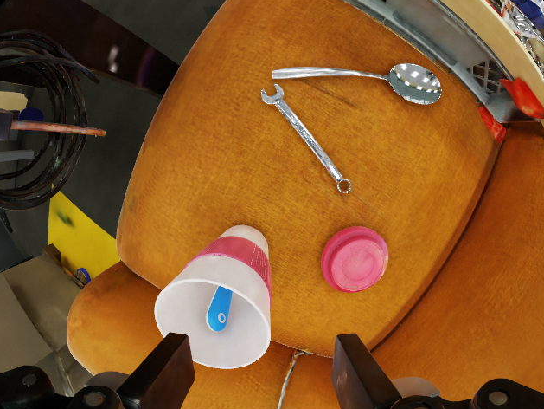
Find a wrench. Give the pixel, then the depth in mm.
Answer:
[302,132], 277 mm

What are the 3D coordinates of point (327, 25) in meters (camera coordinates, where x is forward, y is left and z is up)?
(0.246, -0.074, 0.243)

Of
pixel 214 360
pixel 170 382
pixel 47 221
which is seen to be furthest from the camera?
pixel 47 221

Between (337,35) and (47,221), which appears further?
(47,221)

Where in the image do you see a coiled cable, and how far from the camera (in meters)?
[75,64], 0.146 meters

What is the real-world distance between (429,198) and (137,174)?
462 mm

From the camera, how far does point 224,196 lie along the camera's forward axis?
0.996 feet

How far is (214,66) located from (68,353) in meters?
1.155

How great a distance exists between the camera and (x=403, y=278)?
0.316 meters

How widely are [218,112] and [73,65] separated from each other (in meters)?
0.192

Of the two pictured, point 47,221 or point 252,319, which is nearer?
point 252,319

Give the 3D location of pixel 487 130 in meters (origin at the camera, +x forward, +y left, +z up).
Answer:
(0.257, -0.359, 0.124)

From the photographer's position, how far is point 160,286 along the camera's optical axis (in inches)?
13.70

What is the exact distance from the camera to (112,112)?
0.745 metres

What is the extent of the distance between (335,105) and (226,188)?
0.178 m

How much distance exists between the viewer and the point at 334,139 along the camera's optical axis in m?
0.281

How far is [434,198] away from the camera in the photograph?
286mm

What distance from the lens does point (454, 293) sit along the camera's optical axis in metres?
0.264

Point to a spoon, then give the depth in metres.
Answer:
(406, 85), 0.252 metres

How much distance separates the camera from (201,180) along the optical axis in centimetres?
30.3
